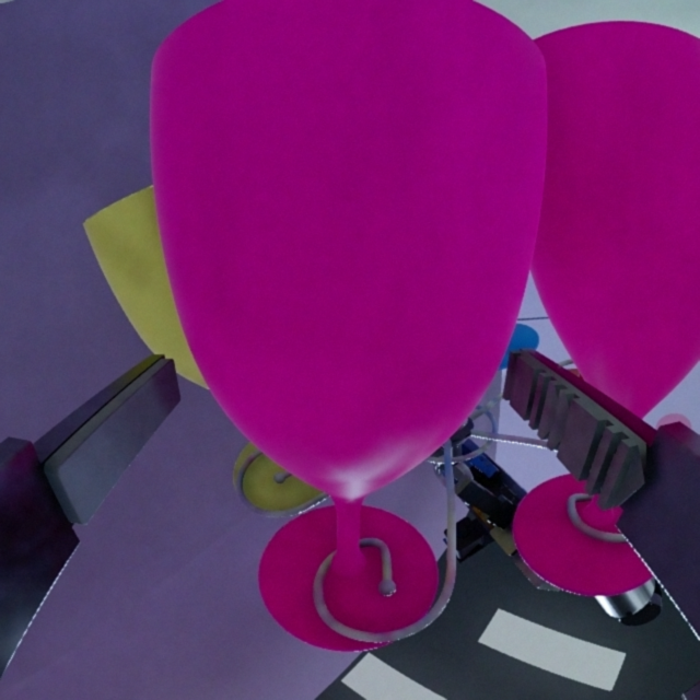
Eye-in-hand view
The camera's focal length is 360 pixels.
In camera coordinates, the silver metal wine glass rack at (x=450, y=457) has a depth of 7 in.
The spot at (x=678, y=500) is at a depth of 1 in.
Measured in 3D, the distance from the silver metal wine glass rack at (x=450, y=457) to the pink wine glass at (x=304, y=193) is 6 in.
